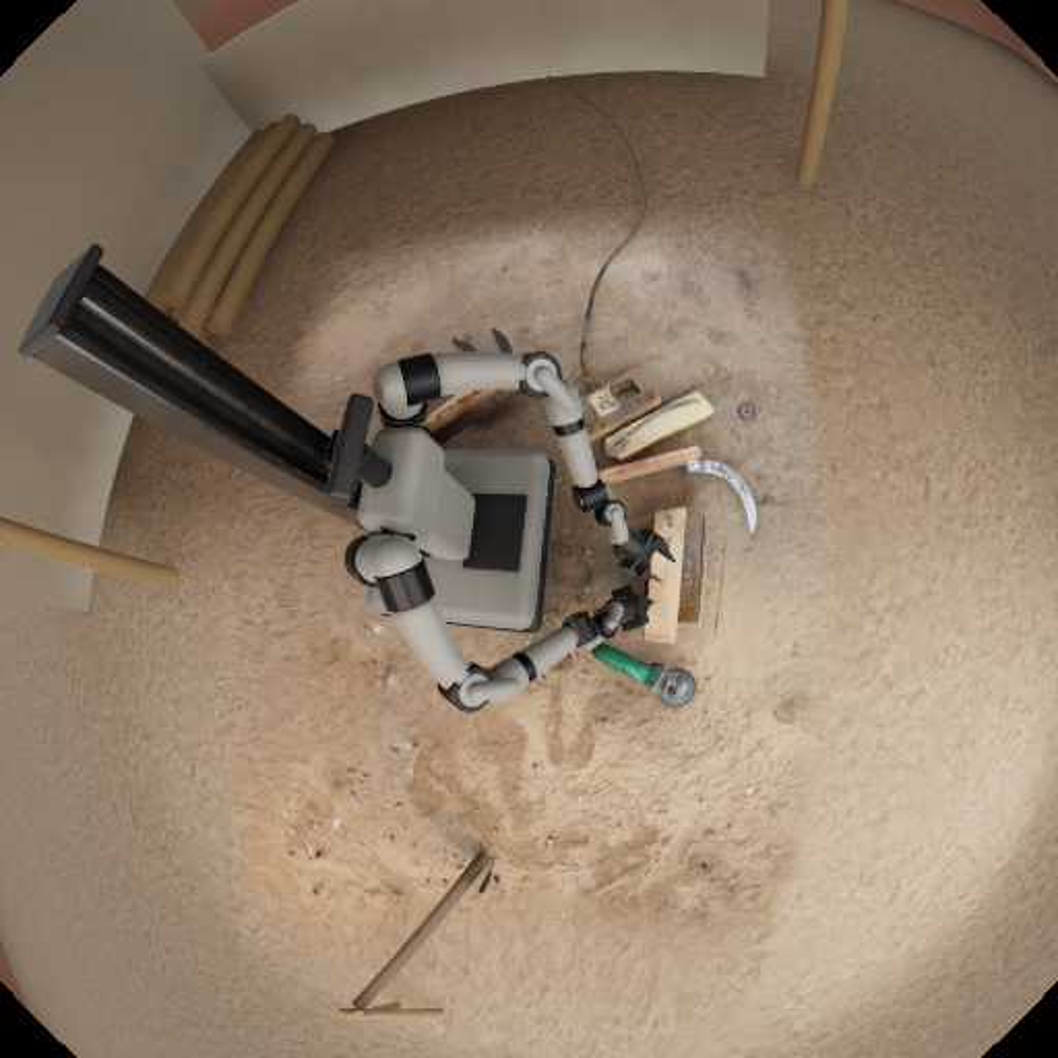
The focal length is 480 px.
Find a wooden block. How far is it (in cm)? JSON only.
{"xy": [697, 565], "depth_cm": 117.9}
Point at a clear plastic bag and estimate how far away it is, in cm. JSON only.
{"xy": [556, 335], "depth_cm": 153.4}
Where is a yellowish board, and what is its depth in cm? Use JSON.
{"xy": [651, 428], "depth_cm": 136.4}
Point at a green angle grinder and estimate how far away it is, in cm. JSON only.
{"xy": [678, 691], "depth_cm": 112.5}
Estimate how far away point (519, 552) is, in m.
1.179
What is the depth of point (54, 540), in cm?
109.6
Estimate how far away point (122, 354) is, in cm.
36.9
